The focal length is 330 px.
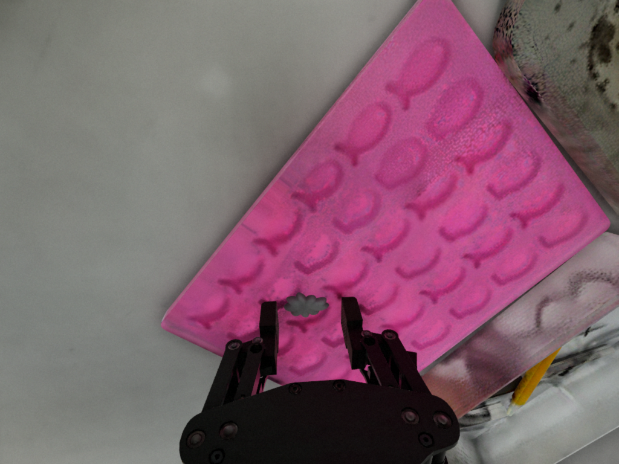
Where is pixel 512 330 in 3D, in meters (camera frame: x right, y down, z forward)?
(0.118, 0.057, 0.190)

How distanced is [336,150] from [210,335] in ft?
0.41

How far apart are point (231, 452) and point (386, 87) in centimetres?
14.1

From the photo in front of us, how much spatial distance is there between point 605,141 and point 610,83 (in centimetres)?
2.4

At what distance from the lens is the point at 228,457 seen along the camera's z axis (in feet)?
0.33

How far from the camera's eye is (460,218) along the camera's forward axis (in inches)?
6.34

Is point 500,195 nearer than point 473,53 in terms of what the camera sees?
No

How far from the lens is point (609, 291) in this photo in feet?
0.53

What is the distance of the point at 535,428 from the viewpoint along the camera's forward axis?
0.23m

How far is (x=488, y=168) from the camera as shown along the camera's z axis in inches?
5.91

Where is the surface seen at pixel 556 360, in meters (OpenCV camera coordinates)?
(0.168, 0.088, 0.223)

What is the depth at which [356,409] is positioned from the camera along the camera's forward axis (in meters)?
0.11

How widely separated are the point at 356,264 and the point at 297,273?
31 mm

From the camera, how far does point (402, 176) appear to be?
150mm

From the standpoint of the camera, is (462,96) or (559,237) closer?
(462,96)

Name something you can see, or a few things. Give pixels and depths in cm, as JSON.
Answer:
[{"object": "dark grey scalloped ornament", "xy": [303, 302], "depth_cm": 17.5}]

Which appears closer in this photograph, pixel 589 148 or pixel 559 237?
pixel 589 148

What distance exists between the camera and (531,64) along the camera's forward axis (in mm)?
126
